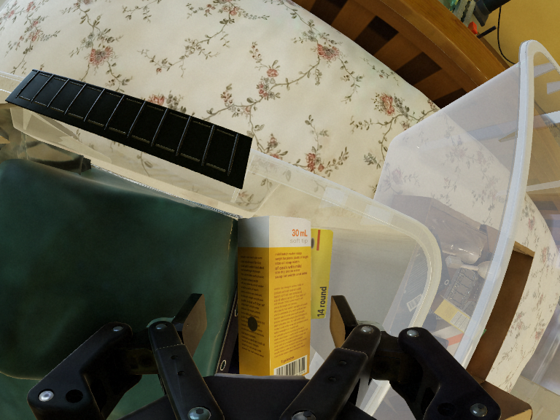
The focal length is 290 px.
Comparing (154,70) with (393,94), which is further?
(393,94)

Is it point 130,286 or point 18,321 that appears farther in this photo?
point 130,286

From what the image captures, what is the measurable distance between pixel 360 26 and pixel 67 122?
1.535ft

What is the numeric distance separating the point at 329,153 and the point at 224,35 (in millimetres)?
224

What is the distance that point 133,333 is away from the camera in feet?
0.354

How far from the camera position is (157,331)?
103mm

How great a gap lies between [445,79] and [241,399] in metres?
0.524

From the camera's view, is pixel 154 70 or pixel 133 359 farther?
pixel 154 70

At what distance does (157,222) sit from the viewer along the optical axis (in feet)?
0.466

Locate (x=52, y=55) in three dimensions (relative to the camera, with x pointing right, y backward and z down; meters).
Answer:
(-0.334, -0.292, -0.226)

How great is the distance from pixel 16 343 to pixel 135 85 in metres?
0.352

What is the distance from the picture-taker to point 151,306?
0.133 metres

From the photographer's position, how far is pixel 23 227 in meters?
0.086

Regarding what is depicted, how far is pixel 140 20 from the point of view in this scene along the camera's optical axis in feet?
1.060

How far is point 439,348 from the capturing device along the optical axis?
8.8 centimetres

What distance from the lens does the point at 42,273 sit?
0.084 metres

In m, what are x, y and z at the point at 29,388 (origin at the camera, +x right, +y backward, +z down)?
(-0.194, -0.135, 0.138)
